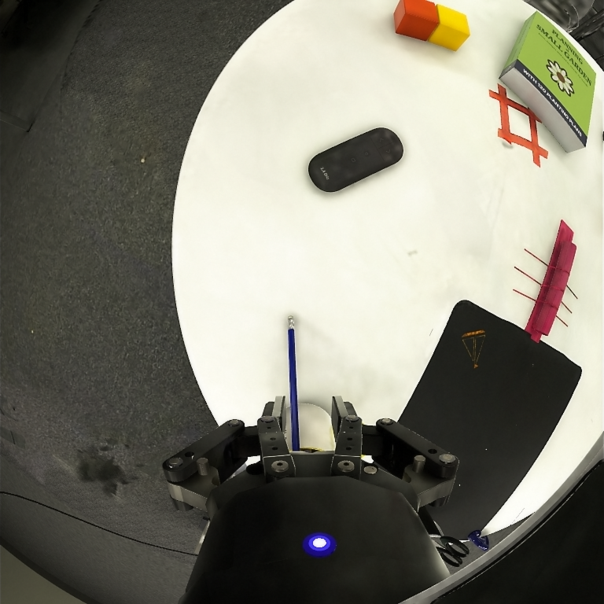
Q: how far away is the red cube near <411, 20> from the pink holder near <556, 292>
A: The distance of the pink holder near <556, 292> from the red cube near <411, 20> is about 0.439 meters.
Q: From where this photo was taken, how far away is the pink holder near <556, 292>?
A: Measured from the camera, the pink holder near <556, 292> is 0.332 meters away.
Q: More than 0.23 meters between the camera and the spot at pixel <227, 342>?
A: Yes
Q: how far away is the blue pencil near <292, 378> from the camera in this shot
A: From the lens, the blue pencil near <292, 378> is about 0.298 meters away.
Q: Distance of the black rounded slab near <350, 155> from the lens?
A: Along the camera's viewing axis, the black rounded slab near <350, 155> is 0.312 meters out.
Q: Need the farther of the green book near <545, 66> and the spot at pixel <534, 463> from the camera.
A: Of the pair the green book near <545, 66> and the spot at pixel <534, 463>, the one farther out is the spot at pixel <534, 463>.
Q: Estimate the camera's range to the yellow cube near <451, 22>.
A: The yellow cube near <451, 22> lies at roughly 0.245 meters from the camera.
Q: In this picture, how far from the camera is the spot at pixel <370, 227>?
A: The spot at pixel <370, 227> is at a depth of 0.334 meters.
